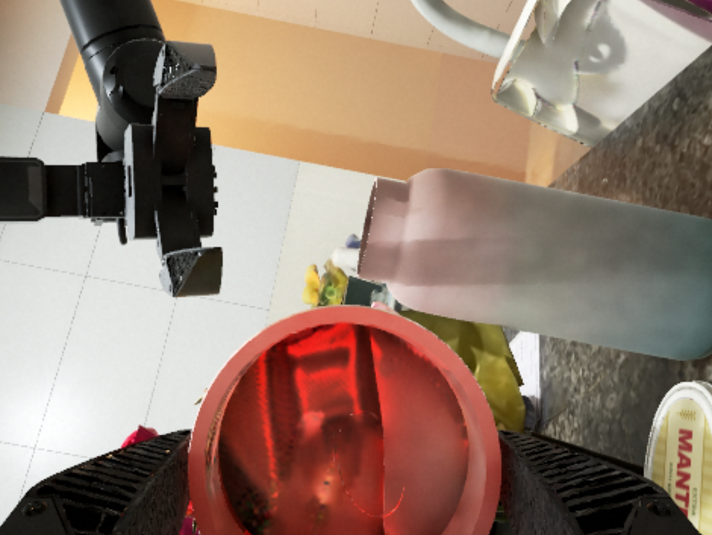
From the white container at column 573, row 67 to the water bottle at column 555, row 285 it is 33.0 cm.
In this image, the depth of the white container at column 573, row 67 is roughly 64.4 cm.
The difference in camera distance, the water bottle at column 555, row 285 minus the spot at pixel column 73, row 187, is -6.5 cm.
